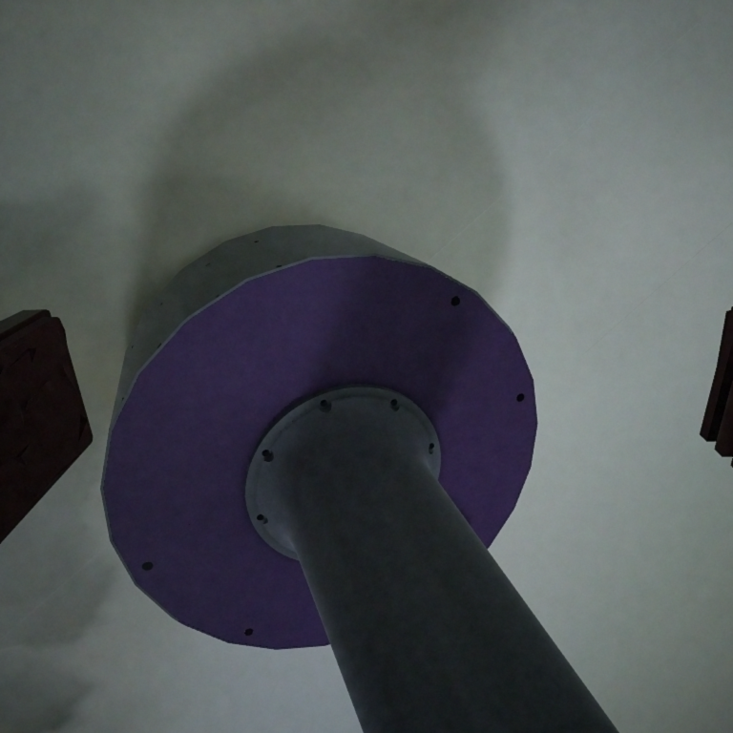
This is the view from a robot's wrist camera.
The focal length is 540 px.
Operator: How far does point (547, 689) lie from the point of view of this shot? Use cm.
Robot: 33.7 cm
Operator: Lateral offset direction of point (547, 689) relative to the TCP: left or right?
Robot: right
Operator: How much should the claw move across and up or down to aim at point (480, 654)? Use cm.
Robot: right: 6.7 cm / down: 28.4 cm
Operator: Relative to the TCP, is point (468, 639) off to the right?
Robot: yes
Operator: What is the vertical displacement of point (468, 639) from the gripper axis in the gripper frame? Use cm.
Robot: down: 28.5 cm
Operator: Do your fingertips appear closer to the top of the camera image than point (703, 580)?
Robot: yes
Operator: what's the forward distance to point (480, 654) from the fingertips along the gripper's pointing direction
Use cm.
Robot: 17.7 cm
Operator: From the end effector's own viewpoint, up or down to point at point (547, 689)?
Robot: down
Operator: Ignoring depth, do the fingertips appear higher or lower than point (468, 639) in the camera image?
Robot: higher
